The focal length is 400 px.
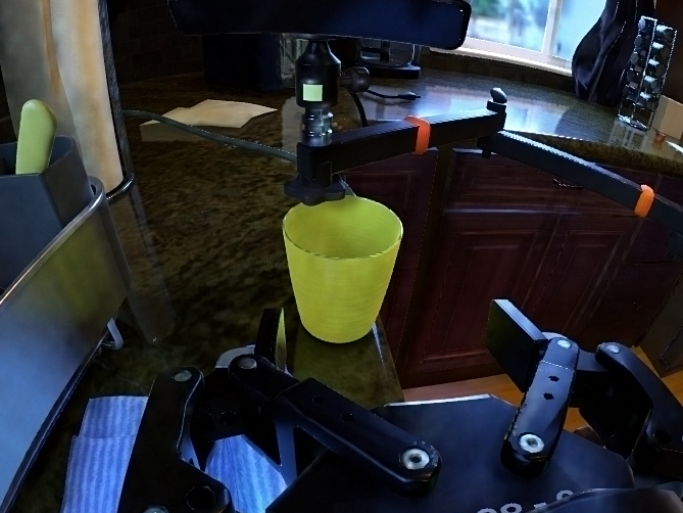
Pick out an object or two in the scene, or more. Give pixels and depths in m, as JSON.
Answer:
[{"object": "spice rack", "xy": [665, 32], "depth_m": 0.819}, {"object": "cream napkin", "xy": [237, 113], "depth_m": 0.680}, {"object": "yellow cup", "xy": [326, 252], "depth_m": 0.303}, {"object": "dish rack", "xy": [67, 322], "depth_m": 0.180}, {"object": "paper towel stand", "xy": [105, 38], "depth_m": 0.373}, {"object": "green utensil", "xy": [34, 134], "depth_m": 0.144}]

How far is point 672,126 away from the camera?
109.2 centimetres

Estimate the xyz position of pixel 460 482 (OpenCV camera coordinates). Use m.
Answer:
(0.025, 0.045, 0.069)

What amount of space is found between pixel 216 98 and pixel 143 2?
546mm

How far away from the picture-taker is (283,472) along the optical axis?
97 mm

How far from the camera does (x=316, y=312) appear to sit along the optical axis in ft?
0.845

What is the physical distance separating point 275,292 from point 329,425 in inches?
9.84

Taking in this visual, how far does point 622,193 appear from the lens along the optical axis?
1.063 ft

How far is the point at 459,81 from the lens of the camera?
111.3cm

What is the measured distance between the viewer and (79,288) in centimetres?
18.9

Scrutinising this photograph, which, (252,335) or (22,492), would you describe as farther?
(252,335)

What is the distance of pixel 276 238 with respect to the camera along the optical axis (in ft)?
1.260

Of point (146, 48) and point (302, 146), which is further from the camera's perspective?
point (146, 48)

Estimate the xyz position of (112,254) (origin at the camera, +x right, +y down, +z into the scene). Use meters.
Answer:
(-0.141, -0.004, 0.221)

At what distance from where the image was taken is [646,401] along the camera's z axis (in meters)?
0.085

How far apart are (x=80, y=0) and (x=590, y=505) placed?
527 mm

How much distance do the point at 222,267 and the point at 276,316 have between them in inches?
8.72

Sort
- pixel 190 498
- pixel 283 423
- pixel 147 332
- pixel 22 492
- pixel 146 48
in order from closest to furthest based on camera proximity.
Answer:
pixel 190 498 → pixel 283 423 → pixel 22 492 → pixel 147 332 → pixel 146 48
